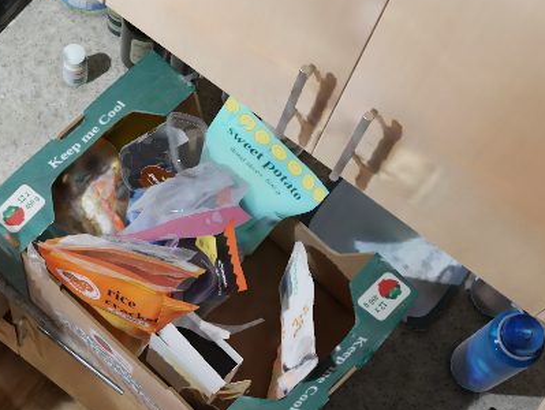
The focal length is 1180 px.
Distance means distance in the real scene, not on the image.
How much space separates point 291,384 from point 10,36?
2.993 ft

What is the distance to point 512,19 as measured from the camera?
1.125 meters

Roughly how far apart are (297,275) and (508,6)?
91.3 centimetres

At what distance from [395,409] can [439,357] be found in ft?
0.423

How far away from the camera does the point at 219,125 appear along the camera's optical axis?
196.9 cm

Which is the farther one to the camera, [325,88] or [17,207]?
[17,207]

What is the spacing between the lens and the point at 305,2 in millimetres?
1325

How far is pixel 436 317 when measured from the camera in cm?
219.7

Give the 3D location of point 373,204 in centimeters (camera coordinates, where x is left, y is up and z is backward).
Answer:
(-19.1, 0.2, -224.3)

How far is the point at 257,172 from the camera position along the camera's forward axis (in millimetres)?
1971

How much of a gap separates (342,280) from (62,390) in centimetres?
109.1

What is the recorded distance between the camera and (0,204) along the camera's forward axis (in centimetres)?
184.2

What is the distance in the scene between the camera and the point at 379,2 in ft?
4.059

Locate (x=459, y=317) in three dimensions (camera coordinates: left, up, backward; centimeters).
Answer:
(-34.4, -20.8, -220.4)

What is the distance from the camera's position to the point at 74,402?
2.905 meters
